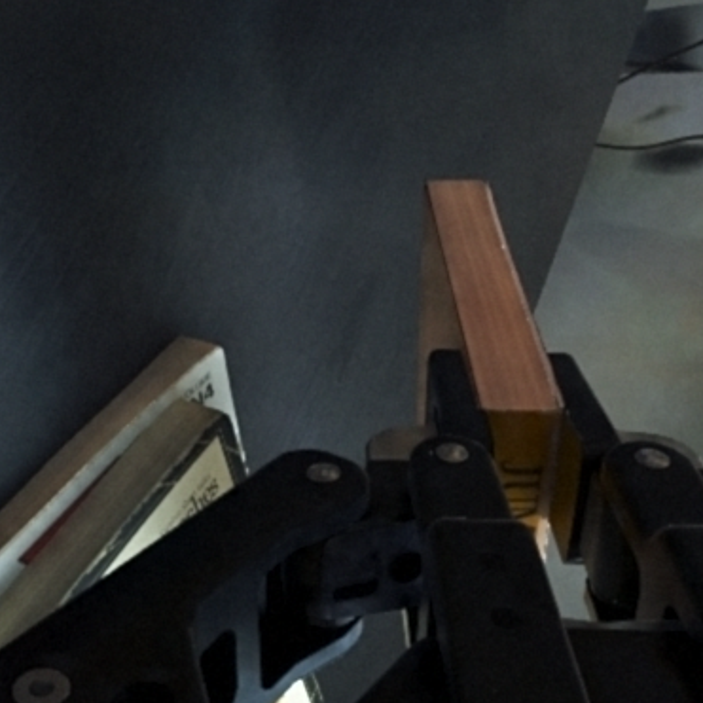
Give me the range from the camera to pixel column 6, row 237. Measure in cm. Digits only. 20.5
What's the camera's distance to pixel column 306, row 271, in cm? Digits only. 33.5
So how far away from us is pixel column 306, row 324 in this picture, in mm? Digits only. 345
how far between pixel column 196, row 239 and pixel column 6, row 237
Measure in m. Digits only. 0.073
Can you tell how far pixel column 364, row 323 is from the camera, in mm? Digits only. 392
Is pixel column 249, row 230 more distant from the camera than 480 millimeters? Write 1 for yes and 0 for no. 0
